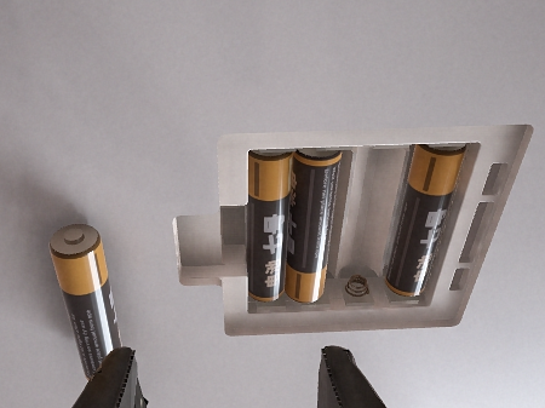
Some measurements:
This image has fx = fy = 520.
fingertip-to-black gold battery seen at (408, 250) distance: 52 millimetres
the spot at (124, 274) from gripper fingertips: 33 millimetres
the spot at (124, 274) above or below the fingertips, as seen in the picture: above
